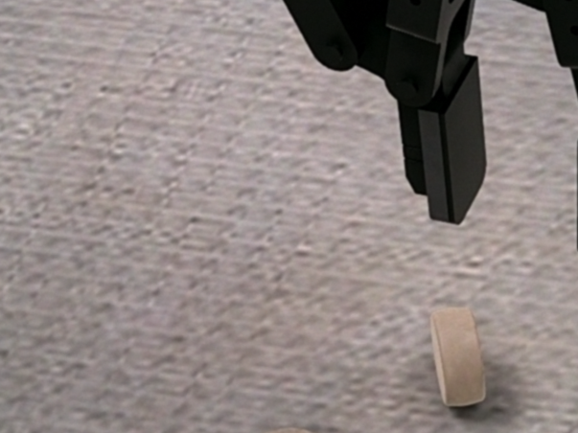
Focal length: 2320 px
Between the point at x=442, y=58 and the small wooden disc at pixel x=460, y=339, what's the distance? approx. 9.3 centimetres
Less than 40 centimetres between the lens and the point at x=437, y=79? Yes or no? no
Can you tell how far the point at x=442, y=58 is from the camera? approx. 52.4 centimetres
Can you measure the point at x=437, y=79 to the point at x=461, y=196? approx. 4.0 centimetres
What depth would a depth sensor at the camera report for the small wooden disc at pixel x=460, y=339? approx. 58.8 centimetres
